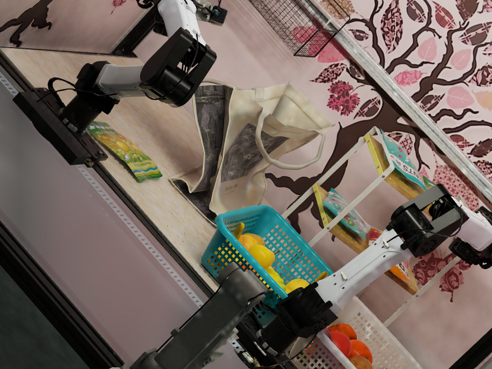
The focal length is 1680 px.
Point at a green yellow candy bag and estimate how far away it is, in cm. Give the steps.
Location: (120, 144)
Edges: (95, 121), (153, 178)
Size in pixels = √((153 − 95)² + (178 − 121)²) = 81 px
Real size ≈ 17.5 cm
Depth = focal length × real size ÷ size in pixels = 1680 × 17.5 ÷ 81 = 363.0 cm
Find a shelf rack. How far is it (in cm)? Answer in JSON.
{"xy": [353, 241], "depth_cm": 375.8}
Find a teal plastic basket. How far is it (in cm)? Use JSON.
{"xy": [259, 224], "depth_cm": 369.7}
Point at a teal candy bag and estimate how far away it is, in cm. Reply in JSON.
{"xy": [357, 228], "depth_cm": 376.7}
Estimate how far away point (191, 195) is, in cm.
370.7
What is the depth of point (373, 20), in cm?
403.5
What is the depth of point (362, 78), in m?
4.060
